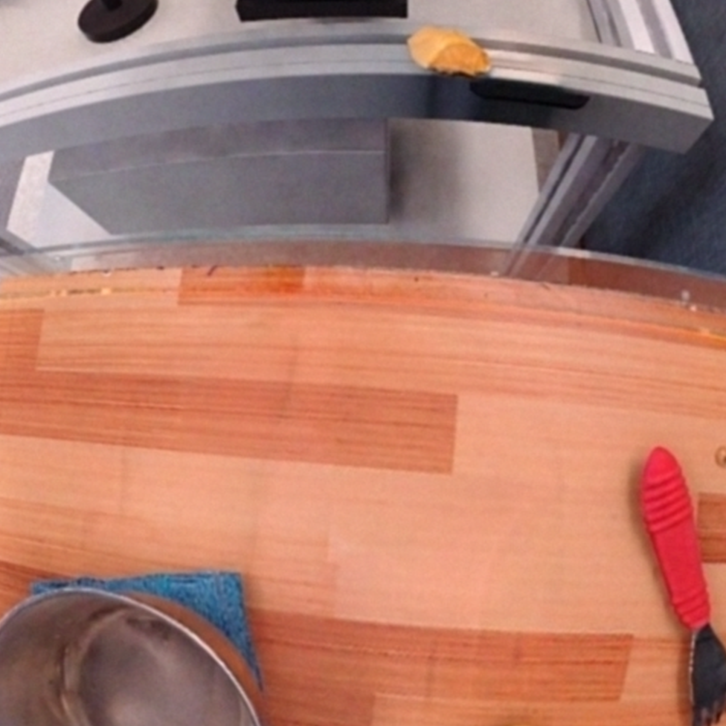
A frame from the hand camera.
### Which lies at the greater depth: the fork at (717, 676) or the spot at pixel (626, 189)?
the spot at pixel (626, 189)

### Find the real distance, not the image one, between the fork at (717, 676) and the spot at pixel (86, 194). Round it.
0.66m

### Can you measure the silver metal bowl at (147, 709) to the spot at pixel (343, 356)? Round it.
0.17m

